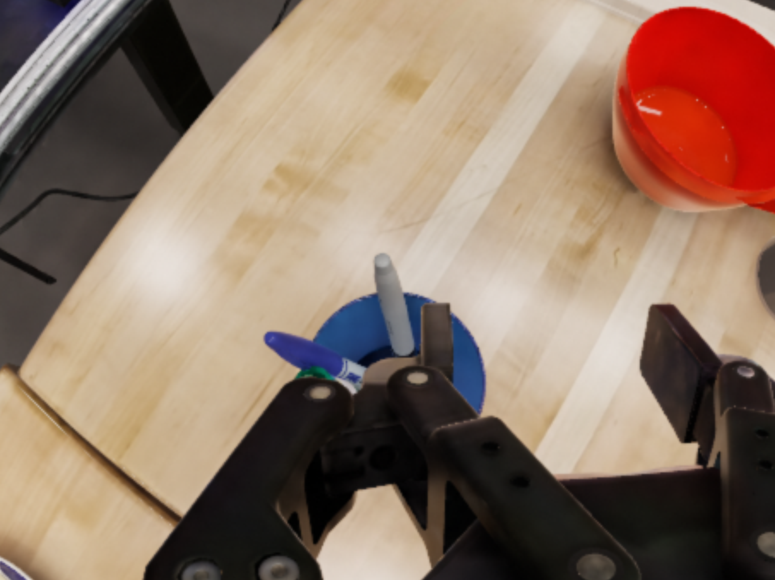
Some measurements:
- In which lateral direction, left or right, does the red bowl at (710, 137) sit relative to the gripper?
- right
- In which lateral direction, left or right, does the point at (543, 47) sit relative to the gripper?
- right
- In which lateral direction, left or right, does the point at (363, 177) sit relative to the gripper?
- left
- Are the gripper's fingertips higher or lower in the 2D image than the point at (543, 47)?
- lower
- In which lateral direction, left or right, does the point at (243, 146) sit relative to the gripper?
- left
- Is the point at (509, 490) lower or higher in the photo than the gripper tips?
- lower
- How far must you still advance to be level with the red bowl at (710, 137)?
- 27.1 cm
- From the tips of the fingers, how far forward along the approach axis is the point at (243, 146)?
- 25.0 cm
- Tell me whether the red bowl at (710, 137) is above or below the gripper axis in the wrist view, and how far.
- up by 1.7 cm
